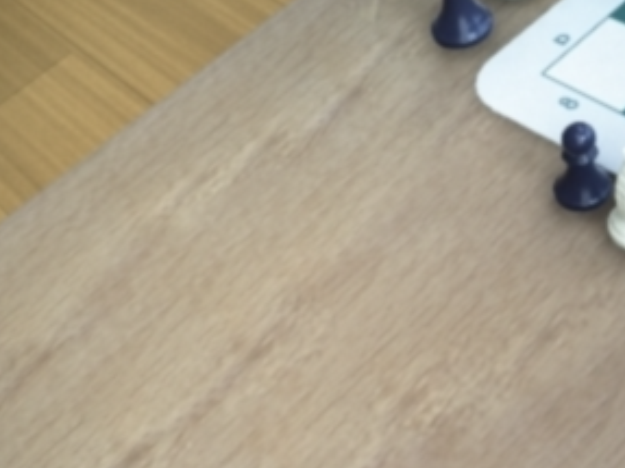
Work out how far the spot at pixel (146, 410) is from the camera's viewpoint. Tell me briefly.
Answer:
The depth is 40.2cm.
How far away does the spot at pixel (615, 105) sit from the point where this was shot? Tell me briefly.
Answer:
Around 43.9cm.
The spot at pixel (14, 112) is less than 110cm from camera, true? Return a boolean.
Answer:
false
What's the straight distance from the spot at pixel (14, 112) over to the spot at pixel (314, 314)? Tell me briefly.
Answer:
It comes to 146.5cm.
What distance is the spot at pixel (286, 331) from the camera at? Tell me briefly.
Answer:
It's roughly 40.9cm from the lens.
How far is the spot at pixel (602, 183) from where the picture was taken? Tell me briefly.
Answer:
40.8cm, roughly.
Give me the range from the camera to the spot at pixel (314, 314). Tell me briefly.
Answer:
Maybe 41.2cm.
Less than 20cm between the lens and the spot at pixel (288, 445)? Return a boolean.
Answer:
false
